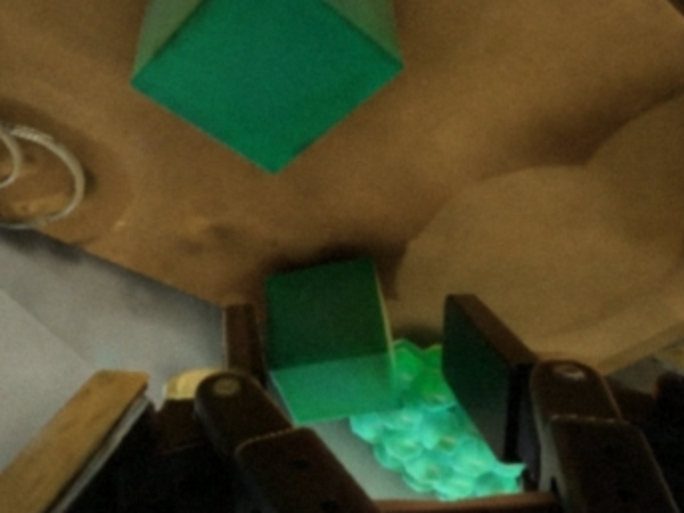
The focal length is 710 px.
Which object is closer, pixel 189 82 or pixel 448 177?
pixel 189 82

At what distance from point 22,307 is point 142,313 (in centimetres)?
3.4

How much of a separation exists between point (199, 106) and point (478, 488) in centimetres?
14.3

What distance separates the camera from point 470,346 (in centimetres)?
15.8

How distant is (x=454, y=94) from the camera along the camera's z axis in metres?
0.15

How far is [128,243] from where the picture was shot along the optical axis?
176 millimetres

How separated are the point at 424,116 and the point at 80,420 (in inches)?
3.67

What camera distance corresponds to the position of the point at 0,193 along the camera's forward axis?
15.7 cm

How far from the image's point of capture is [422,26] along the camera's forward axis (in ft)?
0.44

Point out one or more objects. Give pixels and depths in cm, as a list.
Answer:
- green block (307,364): 17.0 cm
- metal rings (8,130): 13.8 cm

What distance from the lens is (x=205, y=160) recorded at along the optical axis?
0.16m

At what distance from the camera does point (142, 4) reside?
12.5 centimetres

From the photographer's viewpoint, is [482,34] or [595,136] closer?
[482,34]

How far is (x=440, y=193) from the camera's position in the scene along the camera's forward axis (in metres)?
0.17

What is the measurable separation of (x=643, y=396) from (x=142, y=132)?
4.28 inches

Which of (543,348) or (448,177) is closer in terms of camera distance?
(448,177)

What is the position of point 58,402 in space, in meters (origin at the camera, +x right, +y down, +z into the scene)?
(-0.059, 0.030, 0.141)

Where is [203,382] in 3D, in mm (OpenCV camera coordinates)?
(-24, 22, 121)
